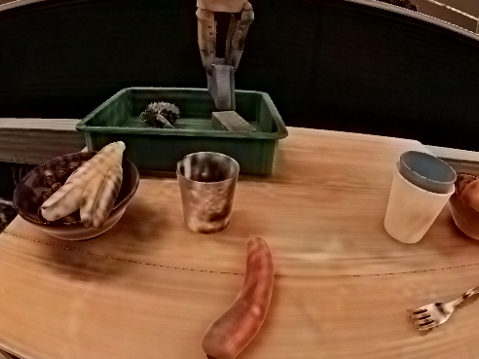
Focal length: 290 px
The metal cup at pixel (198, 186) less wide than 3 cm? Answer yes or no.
No

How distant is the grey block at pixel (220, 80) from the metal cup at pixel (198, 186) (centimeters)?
Approx. 18.0 cm

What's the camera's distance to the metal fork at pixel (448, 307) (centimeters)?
Approx. 22.2 cm

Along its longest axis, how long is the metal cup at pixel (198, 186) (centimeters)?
Approx. 10.1 cm

